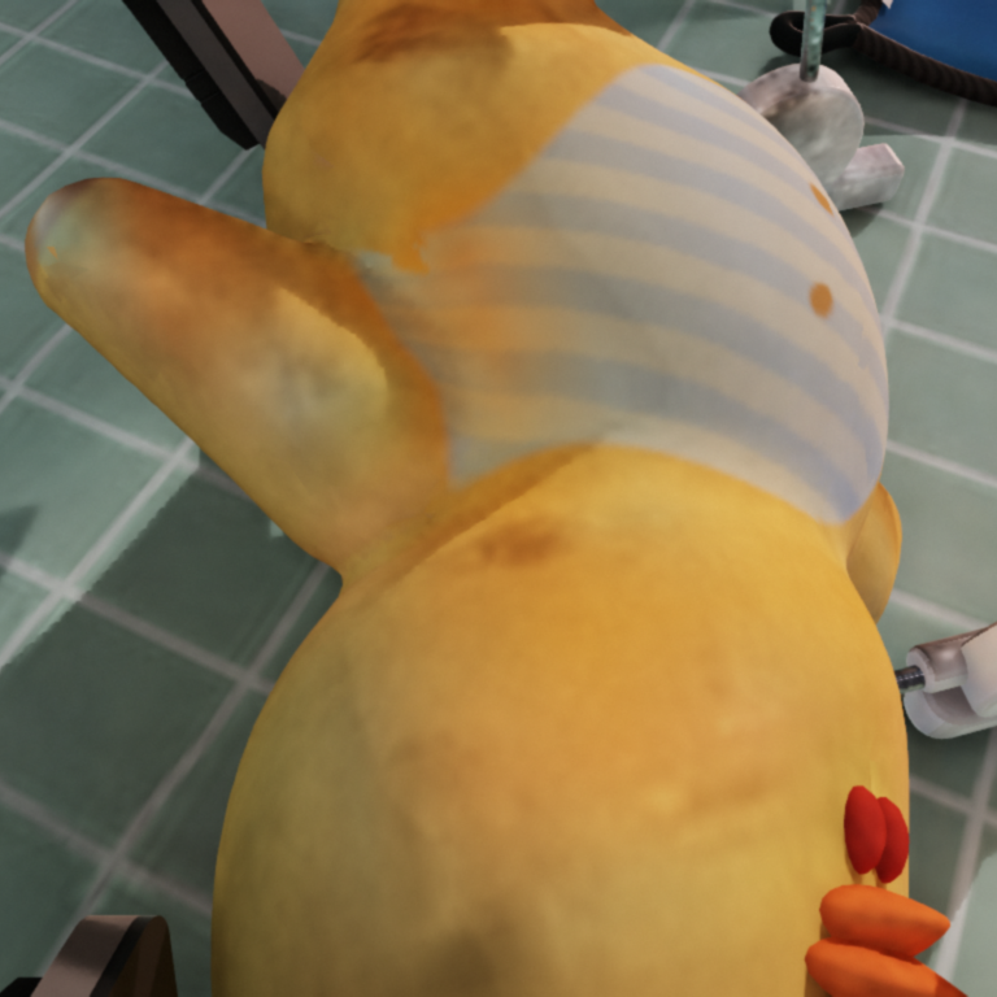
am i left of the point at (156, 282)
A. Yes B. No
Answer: B
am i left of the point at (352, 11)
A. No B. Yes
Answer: A
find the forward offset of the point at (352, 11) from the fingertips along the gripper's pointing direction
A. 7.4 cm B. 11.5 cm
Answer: A
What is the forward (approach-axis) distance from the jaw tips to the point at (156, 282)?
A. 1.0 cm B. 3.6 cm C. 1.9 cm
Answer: B
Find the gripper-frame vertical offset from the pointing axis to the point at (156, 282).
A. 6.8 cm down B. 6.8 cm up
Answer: B
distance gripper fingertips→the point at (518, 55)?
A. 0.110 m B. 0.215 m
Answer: A
